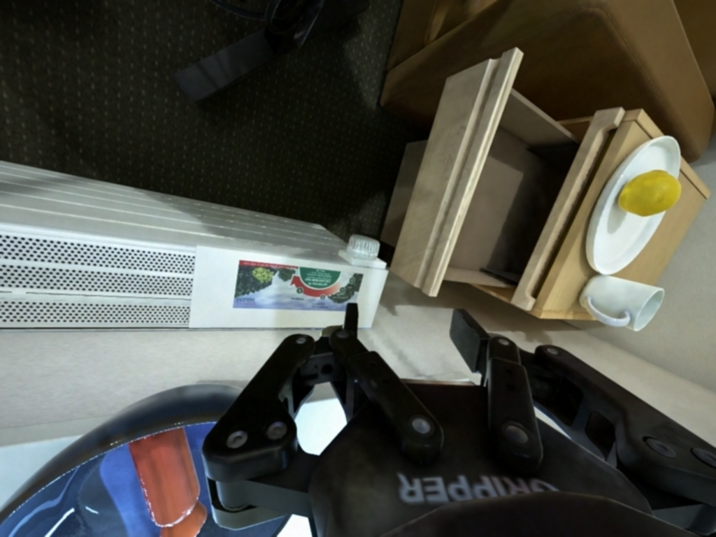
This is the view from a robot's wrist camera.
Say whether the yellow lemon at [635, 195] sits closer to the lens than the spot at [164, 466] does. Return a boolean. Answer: False
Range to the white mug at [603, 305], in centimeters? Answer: 50.1cm
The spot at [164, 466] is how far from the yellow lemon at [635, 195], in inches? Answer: 28.1in
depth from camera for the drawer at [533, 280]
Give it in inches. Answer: 20.2in
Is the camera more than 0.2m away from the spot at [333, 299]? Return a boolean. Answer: True
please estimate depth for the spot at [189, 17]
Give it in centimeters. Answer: 66.7cm
